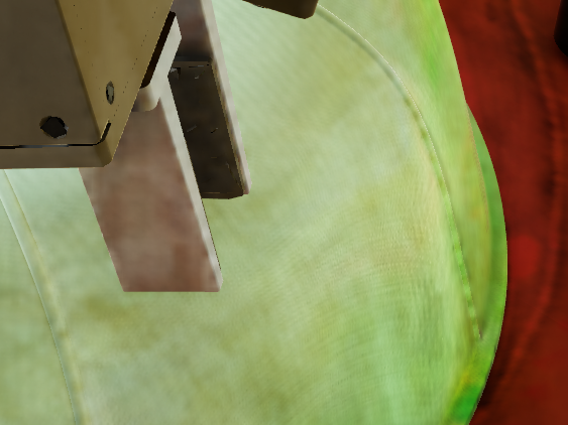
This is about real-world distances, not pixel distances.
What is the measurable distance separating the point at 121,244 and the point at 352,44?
0.200 meters

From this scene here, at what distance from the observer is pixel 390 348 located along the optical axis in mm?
628

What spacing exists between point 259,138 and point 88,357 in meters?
0.093

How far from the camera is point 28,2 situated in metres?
0.325

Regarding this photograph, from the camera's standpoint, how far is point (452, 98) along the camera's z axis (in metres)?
0.685

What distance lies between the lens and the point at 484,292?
71.8 centimetres

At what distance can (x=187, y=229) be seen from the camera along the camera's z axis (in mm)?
436

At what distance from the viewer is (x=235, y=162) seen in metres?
0.467

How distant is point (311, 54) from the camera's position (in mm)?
608

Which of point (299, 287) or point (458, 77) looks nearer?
point (299, 287)

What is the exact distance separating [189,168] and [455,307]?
0.267 meters

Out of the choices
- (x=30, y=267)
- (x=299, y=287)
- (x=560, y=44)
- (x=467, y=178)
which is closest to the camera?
(x=30, y=267)

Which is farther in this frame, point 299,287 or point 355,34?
point 355,34

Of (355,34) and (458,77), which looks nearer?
(355,34)

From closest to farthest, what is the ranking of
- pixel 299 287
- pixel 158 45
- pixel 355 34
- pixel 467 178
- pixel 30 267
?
pixel 158 45, pixel 30 267, pixel 299 287, pixel 355 34, pixel 467 178

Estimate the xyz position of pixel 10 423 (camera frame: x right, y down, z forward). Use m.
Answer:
(-0.079, 0.061, 0.530)

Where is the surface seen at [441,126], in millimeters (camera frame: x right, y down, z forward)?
(56, -31, 663)

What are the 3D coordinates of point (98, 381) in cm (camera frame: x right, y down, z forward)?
(-5.5, 5.0, 54.0)

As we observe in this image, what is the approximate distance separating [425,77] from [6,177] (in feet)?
0.583

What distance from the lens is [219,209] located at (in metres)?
0.564

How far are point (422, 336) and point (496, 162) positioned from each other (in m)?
0.163

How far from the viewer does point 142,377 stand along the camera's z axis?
54.8 centimetres

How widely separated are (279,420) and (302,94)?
0.105 metres
